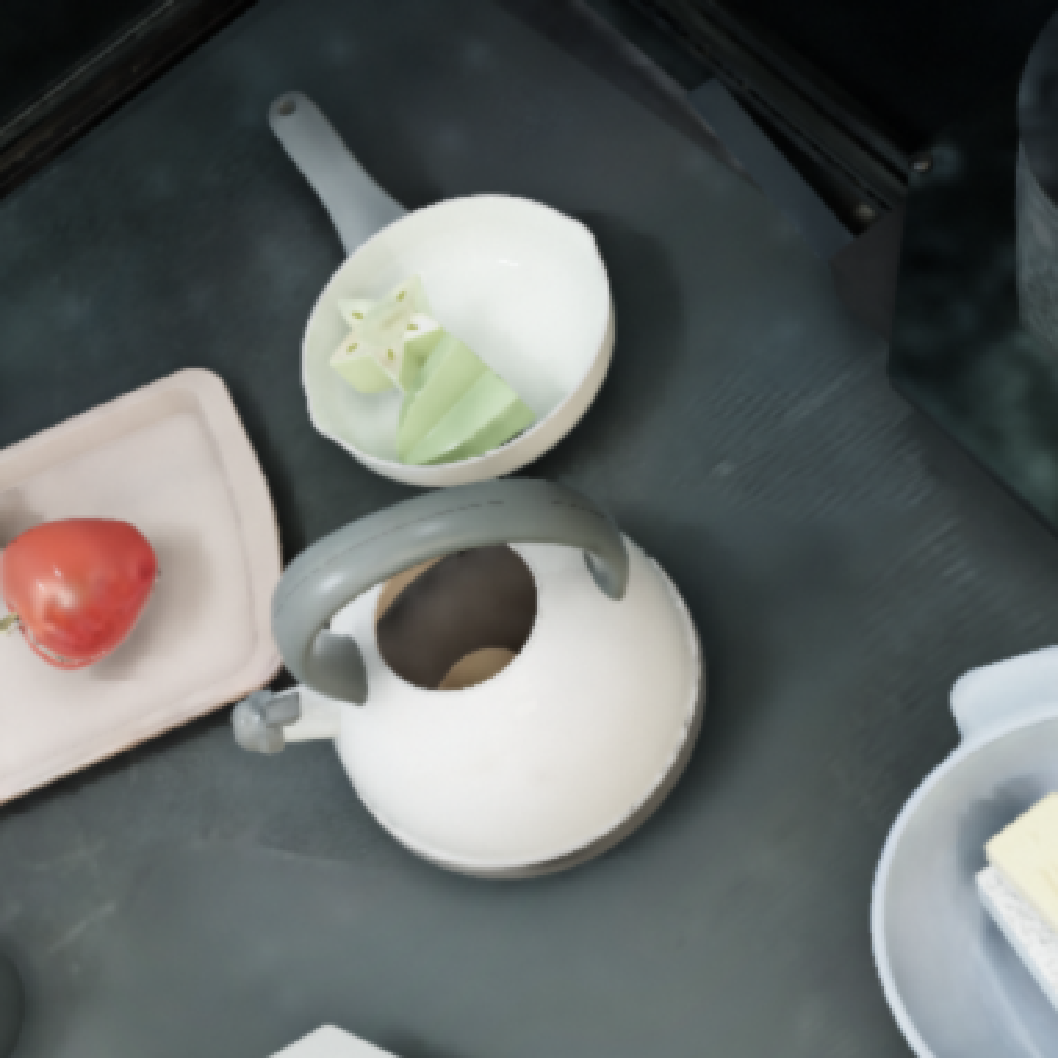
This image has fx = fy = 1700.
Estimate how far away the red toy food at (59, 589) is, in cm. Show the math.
Actual size ~ 5.4 cm
Endpoints: (0, 589), (155, 589)
Size in the image = 155 - 0 = 155 px
Depth = focal length * actual size / size in the image = 1700 * 5.4 / 155 = 59.2 cm
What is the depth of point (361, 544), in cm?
47.0
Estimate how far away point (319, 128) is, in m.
0.669
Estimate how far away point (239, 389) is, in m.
0.675
